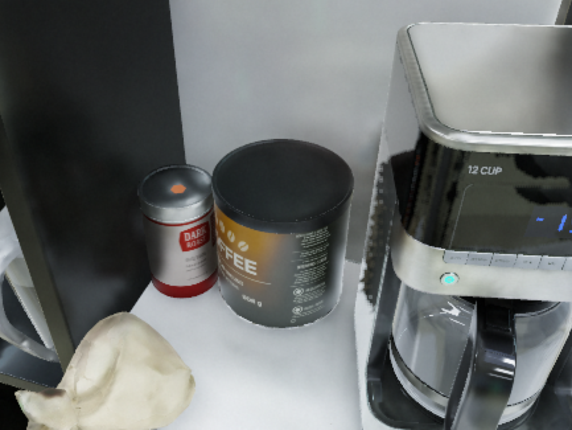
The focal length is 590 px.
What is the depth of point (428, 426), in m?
0.548
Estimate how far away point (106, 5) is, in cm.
58.6
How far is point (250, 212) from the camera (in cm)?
61.6
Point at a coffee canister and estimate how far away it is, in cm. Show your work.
Location: (255, 278)
Opposite edges: (218, 265), (343, 267)
Size in the image = sqrt((343 - 218)**2 + (267 - 265)**2) = 125 px
Physical size ~ 14.7 cm
Distance from the camera = focal length * physical size / size in the image = 590 * 14.7 / 125 = 69.4 cm
